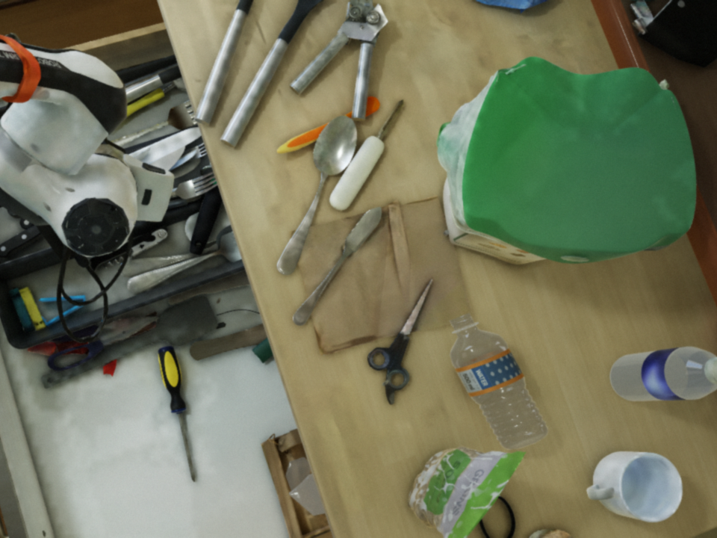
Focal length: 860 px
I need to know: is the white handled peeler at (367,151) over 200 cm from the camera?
No
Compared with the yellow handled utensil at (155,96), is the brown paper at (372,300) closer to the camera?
Yes
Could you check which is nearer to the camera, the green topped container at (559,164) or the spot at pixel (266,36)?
The green topped container at (559,164)
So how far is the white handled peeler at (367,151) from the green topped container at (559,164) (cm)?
28.8 cm
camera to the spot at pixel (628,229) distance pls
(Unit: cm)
96.4 cm
